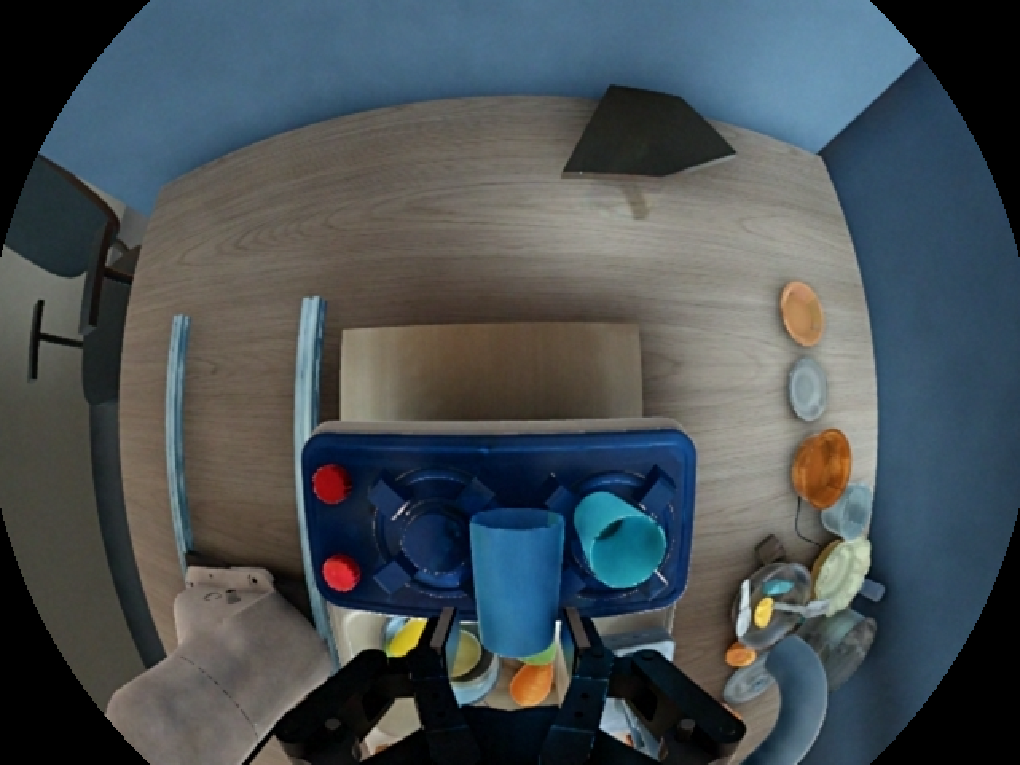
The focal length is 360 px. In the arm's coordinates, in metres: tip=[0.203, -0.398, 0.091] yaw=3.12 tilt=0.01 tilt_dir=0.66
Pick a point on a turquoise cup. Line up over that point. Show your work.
Turquoise cup: at (622, 544)
Where the gripper would land: (510, 600)
Error right in the image: about 0.054 m
Error up in the image: about 0.041 m
Image right, in the arm's axes = (cos(yaw), sin(yaw)) = (cos(3.12), sin(3.12)) = (-1.000, 0.022)
Image up, in the arm's axes = (-sin(yaw), cos(yaw)) = (-0.022, -1.000)
Move = error right * image right + error up * image up = 0.054 * (-1.000, 0.022) + 0.041 * (-0.022, -1.000) = (-0.055, -0.040) m
New position = tip + move = (0.203, -0.398) + (-0.055, -0.040) = (0.148, -0.438) m
Distance to move = sqrt((-0.055)^2 + (-0.040)^2) = 0.068 m
Lined up to begin with (within 0.02 m)? 0.068 >= 0.02, so no
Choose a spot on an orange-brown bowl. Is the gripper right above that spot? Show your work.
Orange-brown bowl: at (818, 486)
Where the gripper would land: (510, 600)
Error right in the image: about 0.354 m
Error up in the image: about 0.012 m
Image right, in the arm's axes = (cos(yaw), sin(yaw)) = (cos(3.12), sin(3.12)) = (-1.000, 0.022)
Image up, in the arm's axes = (-sin(yaw), cos(yaw)) = (-0.022, -1.000)
Move = error right * image right + error up * image up = 0.354 * (-1.000, 0.022) + 0.012 * (-0.022, -1.000) = (-0.354, -0.004) m
New position = tip + move = (0.203, -0.398) + (-0.354, -0.004) = (-0.151, -0.402) m
Distance to move = sqrt((-0.354)^2 + (-0.004)^2) = 0.354 m
Lined up (within 0.02 m)? 0.354 >= 0.02, so no
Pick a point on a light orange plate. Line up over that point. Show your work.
Light orange plate: at (807, 325)
Where the gripper would land: (510, 600)
Error right in the image: about 0.338 m
Error up in the image: about 0.197 m
Image right, in the arm's axes = (cos(yaw), sin(yaw)) = (cos(3.12), sin(3.12)) = (-1.000, 0.022)
Image up, in the arm's axes = (-sin(yaw), cos(yaw)) = (-0.022, -1.000)
Move = error right * image right + error up * image up = 0.338 * (-1.000, 0.022) + 0.197 * (-0.022, -1.000) = (-0.342, -0.190) m
New position = tip + move = (0.203, -0.398) + (-0.342, -0.190) = (-0.139, -0.588) m
Distance to move = sqrt((-0.342)^2 + (-0.190)^2) = 0.391 m
Lined up to begin with (within 0.02 m)? 0.391 >= 0.02, so no
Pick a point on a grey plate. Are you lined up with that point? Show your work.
Grey plate: at (802, 396)
Where the gripper would land: (510, 600)
Error right in the image: about 0.320 m
Error up in the image: about 0.117 m
Image right, in the arm's axes = (cos(yaw), sin(yaw)) = (cos(3.12), sin(3.12)) = (-1.000, 0.022)
Image up, in the arm's axes = (-sin(yaw), cos(yaw)) = (-0.022, -1.000)
Move = error right * image right + error up * image up = 0.320 * (-1.000, 0.022) + 0.117 * (-0.022, -1.000) = (-0.323, -0.110) m
New position = tip + move = (0.203, -0.398) + (-0.323, -0.110) = (-0.120, -0.508) m
Distance to move = sqrt((-0.323)^2 + (-0.110)^2) = 0.341 m
Lined up (within 0.02 m)? 0.341 >= 0.02, so no
